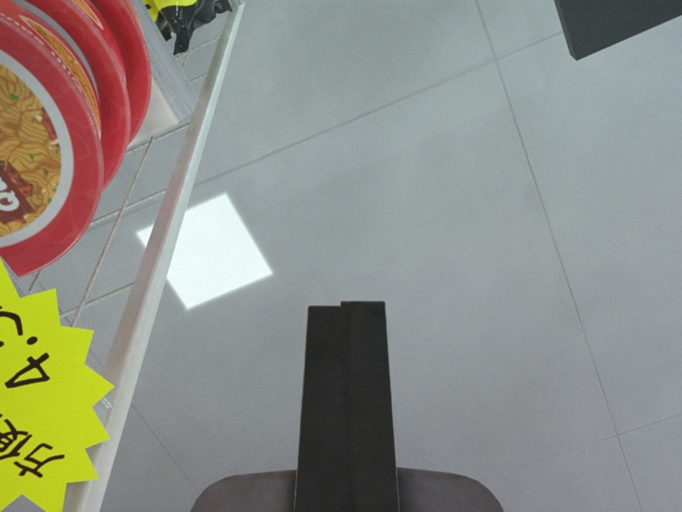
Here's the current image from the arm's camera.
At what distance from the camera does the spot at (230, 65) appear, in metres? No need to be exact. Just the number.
1.09
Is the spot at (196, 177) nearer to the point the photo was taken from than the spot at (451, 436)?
Yes
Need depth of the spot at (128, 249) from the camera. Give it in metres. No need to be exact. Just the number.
1.24
